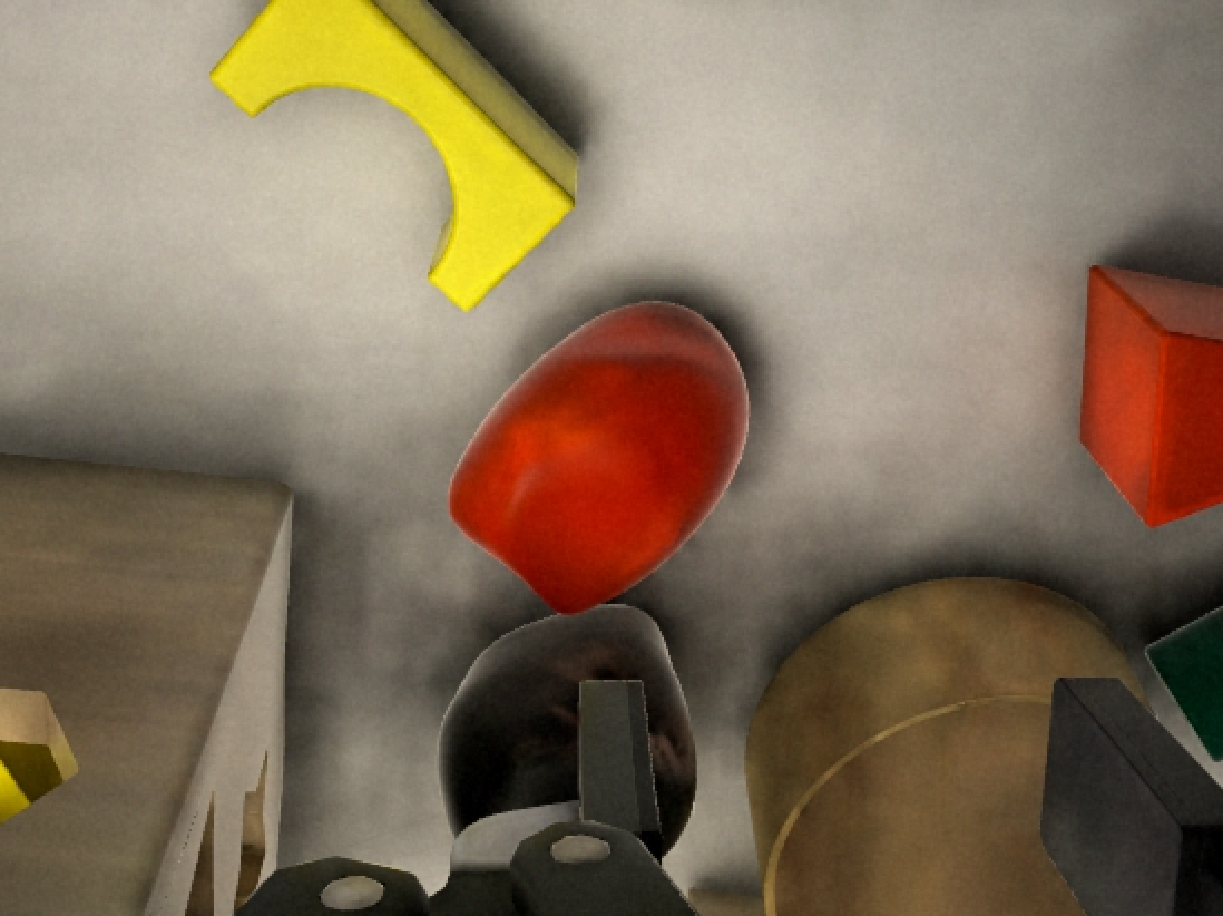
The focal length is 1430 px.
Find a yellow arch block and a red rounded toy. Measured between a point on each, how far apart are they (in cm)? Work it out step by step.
Yellow arch block: at (477, 141), depth: about 24.8 cm
Red rounded toy: at (649, 451), depth: about 26.5 cm
Difference across the image: about 6.1 cm
Depth difference = 26.5 - 24.8 = 1.7 cm
Total distance = sqrt(difference across the image^2 + depth difference^2) = sqrt(6.1^2 + 1.7^2) = 6.3 cm
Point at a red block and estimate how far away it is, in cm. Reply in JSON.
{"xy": [1152, 424], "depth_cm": 27.2}
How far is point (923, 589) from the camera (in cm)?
32.4
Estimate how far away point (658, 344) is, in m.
0.275
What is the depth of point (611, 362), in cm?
26.7
